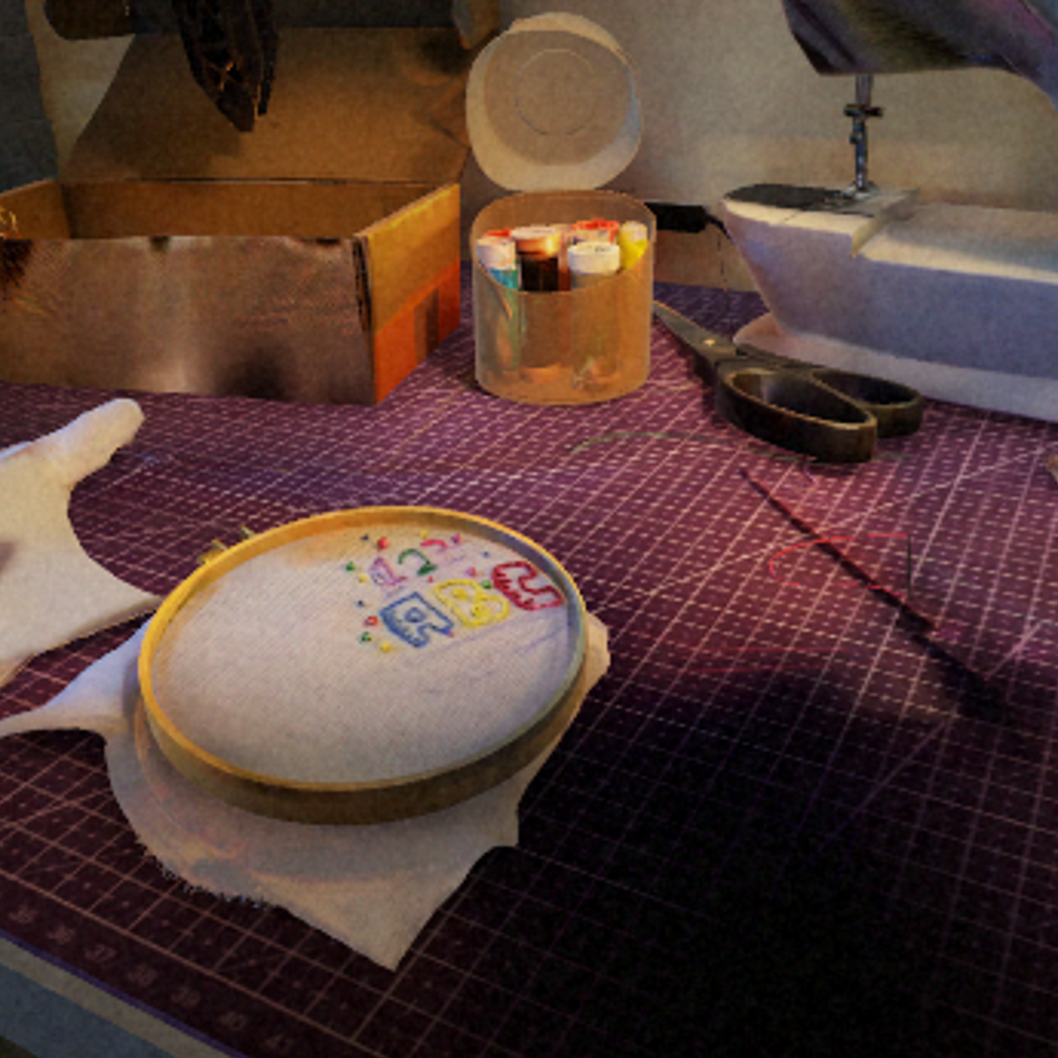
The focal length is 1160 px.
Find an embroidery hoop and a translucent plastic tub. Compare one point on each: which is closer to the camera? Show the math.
Embroidery hoop: pixel (311, 749), depth ≈ 23.5 cm
Translucent plastic tub: pixel (553, 96), depth ≈ 48.6 cm
Compare the depths: 23.5 < 48.6
Closer: embroidery hoop
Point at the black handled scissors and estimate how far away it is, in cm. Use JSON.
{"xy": [801, 403], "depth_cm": 41.1}
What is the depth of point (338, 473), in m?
0.388
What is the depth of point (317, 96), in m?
0.565
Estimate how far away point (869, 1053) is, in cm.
18.1
